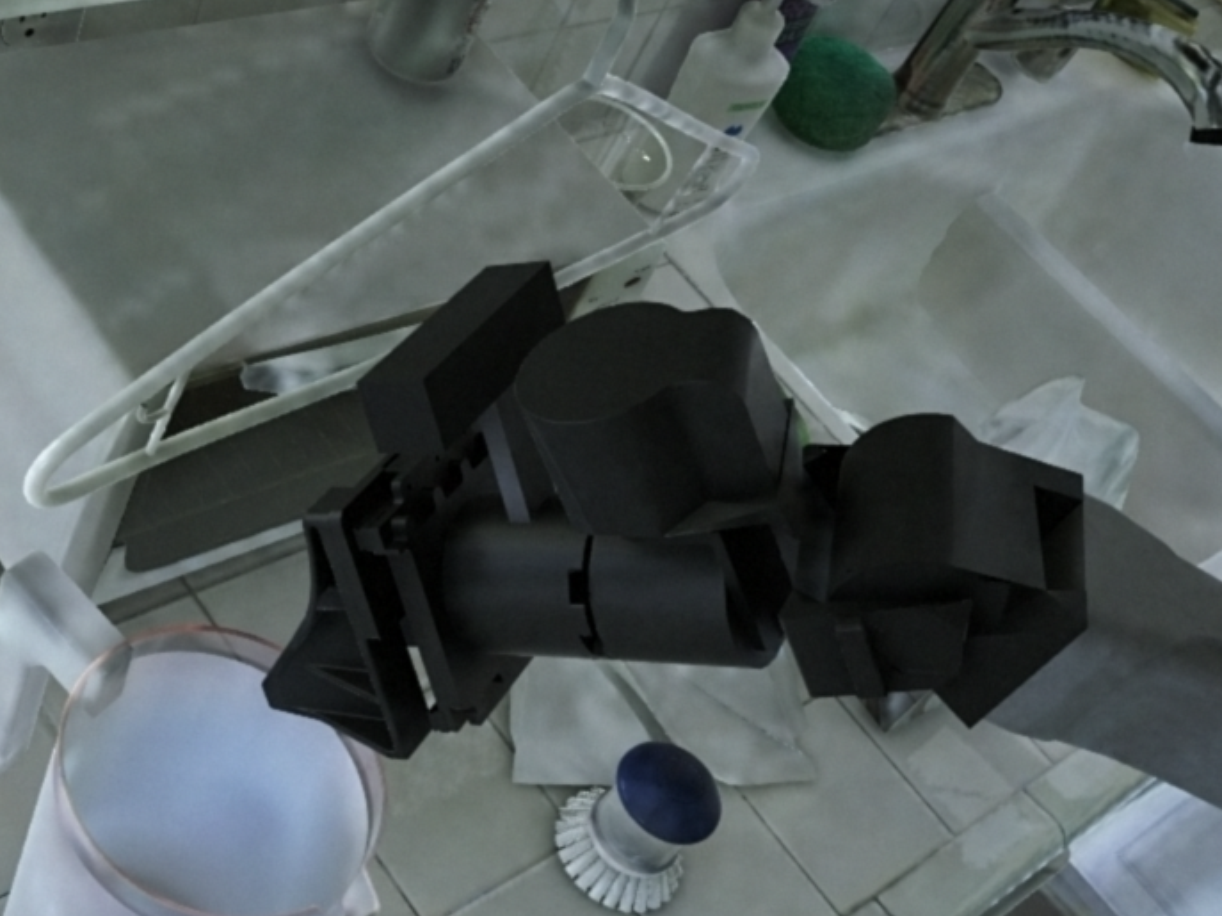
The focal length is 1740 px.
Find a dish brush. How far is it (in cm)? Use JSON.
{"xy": [623, 865], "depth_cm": 90.2}
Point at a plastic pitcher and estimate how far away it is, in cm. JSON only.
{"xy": [171, 907], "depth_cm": 61.0}
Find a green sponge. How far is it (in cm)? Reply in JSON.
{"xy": [836, 86], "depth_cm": 143.4}
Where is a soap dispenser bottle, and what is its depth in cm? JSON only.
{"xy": [717, 79], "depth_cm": 124.2}
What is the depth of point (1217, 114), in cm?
128.7
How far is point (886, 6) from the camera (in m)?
1.522
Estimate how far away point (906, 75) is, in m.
1.531
